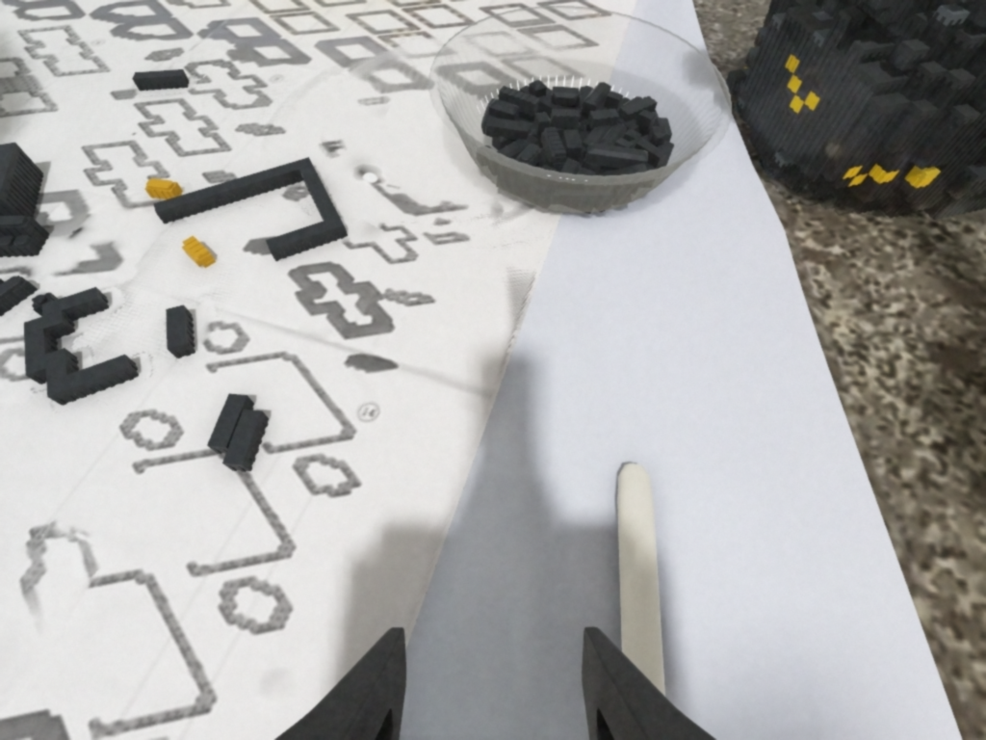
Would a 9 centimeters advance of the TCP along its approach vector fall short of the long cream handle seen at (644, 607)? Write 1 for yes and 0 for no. 0
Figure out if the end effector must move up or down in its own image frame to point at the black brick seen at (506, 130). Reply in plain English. In the wrist camera image, pointing straight at the black brick seen at (506, 130) requires the gripper to move up.
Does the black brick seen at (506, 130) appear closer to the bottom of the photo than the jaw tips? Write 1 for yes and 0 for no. 0.
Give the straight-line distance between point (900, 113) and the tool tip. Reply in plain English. Distance from the claw tips to point (900, 113) is estimated at 26 centimeters.
